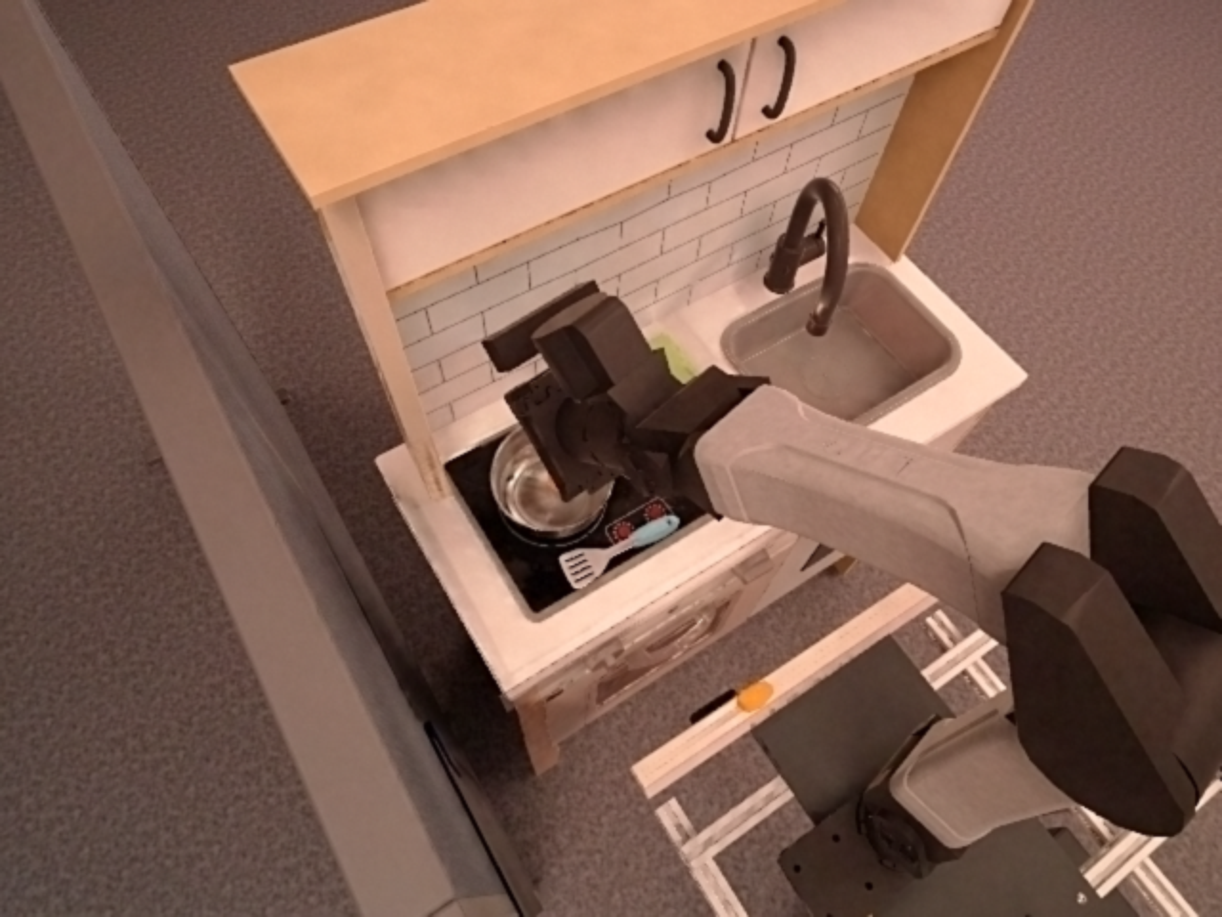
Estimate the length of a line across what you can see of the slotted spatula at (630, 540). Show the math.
True size ≈ 12.3 cm
Opposite edges: (565, 573), (677, 517)
Apparent size = √((677 - 565)² + (573 - 517)²) = 125 px
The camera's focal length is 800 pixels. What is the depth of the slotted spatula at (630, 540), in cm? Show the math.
Distance = focal length · true size / apparent size = 800 · 12.3 / 125 = 78.7 cm
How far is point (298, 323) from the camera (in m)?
1.666
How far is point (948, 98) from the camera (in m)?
0.786
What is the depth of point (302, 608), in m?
0.458
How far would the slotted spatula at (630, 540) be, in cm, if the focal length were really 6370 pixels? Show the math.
Distance = focal length · true size / apparent size = 6370 · 12.3 / 125 = 626.8 cm
